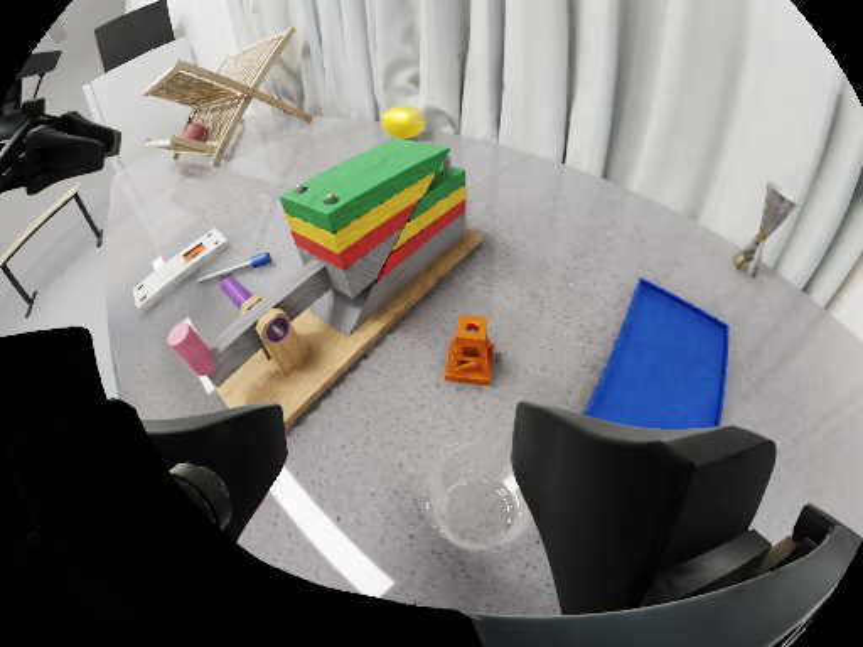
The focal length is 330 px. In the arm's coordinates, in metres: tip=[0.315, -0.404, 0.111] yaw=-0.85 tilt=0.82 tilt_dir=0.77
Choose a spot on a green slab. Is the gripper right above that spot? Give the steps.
Green slab: pixel (358, 177)
Where the gripper would land: (422, 490)
Gap right in the picture ≈ -0.037 m
Gap up in the picture ≈ 0.161 m
Picture right, in the arm's axes = (cos(yaw), sin(yaw)) = (cos(-0.85), sin(-0.85)) = (0.660, -0.751)
Picture up, in the arm's axes = (-sin(yaw), cos(yaw)) = (0.751, 0.660)
Move = gap right · picture right + gap up · picture up = -0.037 · (0.660, -0.751) + 0.161 · (0.751, 0.660) = (0.096, 0.134) m
Target = tip + move = (0.315, -0.404) + (0.096, 0.134) = (0.411, -0.270) m
Length of the move = √(0.096² + 0.134²) = 0.165 m
Lined up (within 0.02 m)? 0.165 ≥ 0.02, so no
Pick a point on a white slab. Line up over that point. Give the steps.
White slab: pixel (206, 243)
Where the gripper would land: (422, 490)
Gap right in the picture ≈ -0.275 m
Gap up in the picture ≈ 0.259 m
Picture right, in the arm's axes = (cos(yaw), sin(yaw)) = (cos(-0.85), sin(-0.85)) = (0.660, -0.751)
Picture up, in the arm's axes = (-sin(yaw), cos(yaw)) = (0.751, 0.660)
Move = gap right · picture right + gap up · picture up = -0.275 · (0.660, -0.751) + 0.259 · (0.751, 0.660) = (0.013, 0.377) m
Target = tip + move = (0.315, -0.404) + (0.013, 0.377) = (0.328, -0.027) m
Length of the move = √(0.013² + 0.377²) = 0.377 m
Lined up already (within 0.02 m)? 0.377 ≥ 0.02, so no
